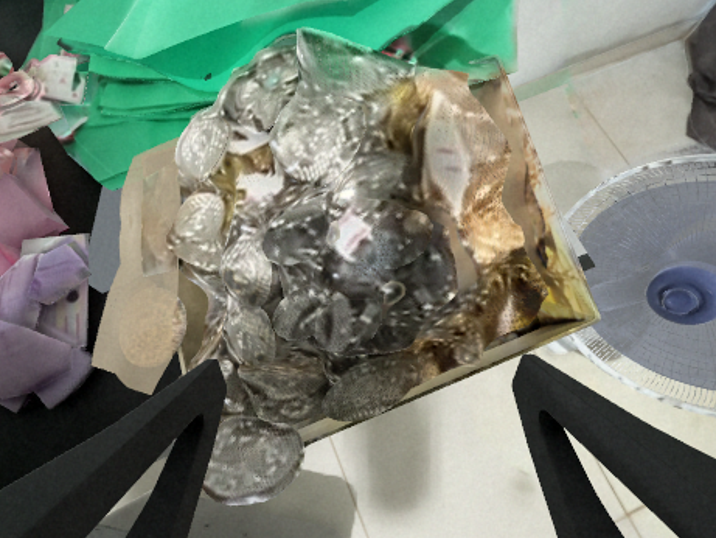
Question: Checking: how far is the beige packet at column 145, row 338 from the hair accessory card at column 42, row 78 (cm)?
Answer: 25.8 cm

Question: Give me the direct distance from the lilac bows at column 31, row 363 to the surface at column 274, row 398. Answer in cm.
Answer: 16.6 cm

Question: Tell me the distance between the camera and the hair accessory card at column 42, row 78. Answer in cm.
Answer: 26.6 cm

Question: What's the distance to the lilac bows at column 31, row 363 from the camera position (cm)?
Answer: 19.8 cm

